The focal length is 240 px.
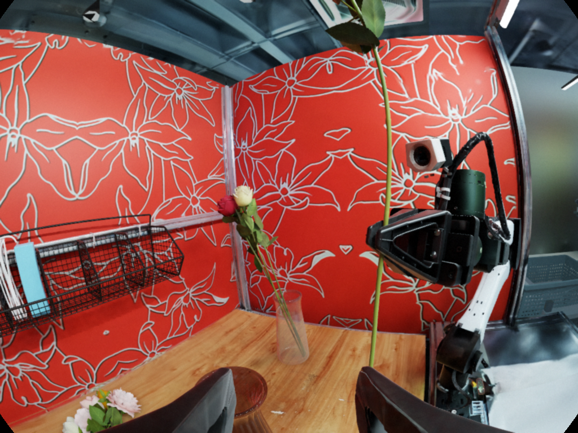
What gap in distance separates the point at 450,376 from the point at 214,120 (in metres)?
1.060

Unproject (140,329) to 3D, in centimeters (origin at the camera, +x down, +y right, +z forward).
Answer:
(33.1, -43.3, 55.9)

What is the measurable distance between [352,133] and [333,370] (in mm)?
670

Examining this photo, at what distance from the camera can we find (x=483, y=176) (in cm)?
23.2

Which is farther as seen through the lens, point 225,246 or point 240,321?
point 225,246

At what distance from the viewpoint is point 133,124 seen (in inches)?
21.87

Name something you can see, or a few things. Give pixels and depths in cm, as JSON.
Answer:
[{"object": "light blue box", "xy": [33, 273], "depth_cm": 25.6}, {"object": "clear vase", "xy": [292, 340], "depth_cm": 54.5}, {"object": "cream rose", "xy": [241, 197], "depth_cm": 55.6}, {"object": "black wire basket", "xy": [124, 234], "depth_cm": 45.4}, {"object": "orange flower", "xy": [103, 395], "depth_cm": 31.8}]

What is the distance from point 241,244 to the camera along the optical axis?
955mm

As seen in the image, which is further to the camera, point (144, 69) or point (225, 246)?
point (225, 246)

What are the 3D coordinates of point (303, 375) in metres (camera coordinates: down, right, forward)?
(0.394, 0.036, 0.509)

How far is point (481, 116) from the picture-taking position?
496 mm

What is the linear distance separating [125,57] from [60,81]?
0.715 ft

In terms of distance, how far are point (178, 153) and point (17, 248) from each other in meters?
0.566

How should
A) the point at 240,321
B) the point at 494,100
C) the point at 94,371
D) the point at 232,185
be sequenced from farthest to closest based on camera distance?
the point at 232,185
the point at 240,321
the point at 494,100
the point at 94,371

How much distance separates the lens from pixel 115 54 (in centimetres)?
45.4

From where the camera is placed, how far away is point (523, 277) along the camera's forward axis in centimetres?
44.9

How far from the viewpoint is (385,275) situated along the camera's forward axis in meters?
0.704

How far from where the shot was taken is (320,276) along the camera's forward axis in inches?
31.93
